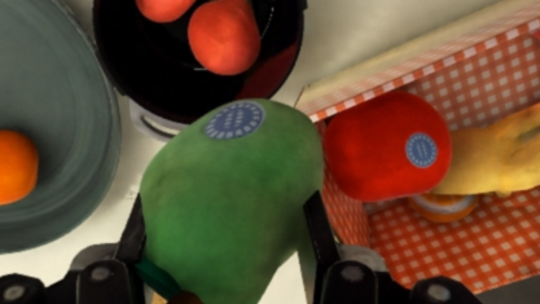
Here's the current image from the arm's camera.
Please compare the yellow plush toy at (526, 159) and the green plush toy at (220, 239) and say which is nearer to the camera. Answer: green plush toy
From this vantage point, how far off is the surface at (367, 250)? Use cm. Just the number. Answer: 13
Compared with the surface at (166, 229), is the surface at (70, 25) farther from the camera? Reply YES or NO. Answer: YES
Estimate the real-world distance between the yellow plush toy at (526, 159) and the green plush toy at (220, 239). Use cm. Just the number. Answer: 28
Distance of the surface at (426, 225) from the lens? Use cm. Just the number. Answer: 37
Not the pixel distance, the real one: how far is the surface at (251, 53) from the surface at (166, 229)? Use cm. Just the number. Answer: 19
Q: distance between the surface at (70, 25) and the surface at (367, 250)? Use cm. Just the number. Answer: 26
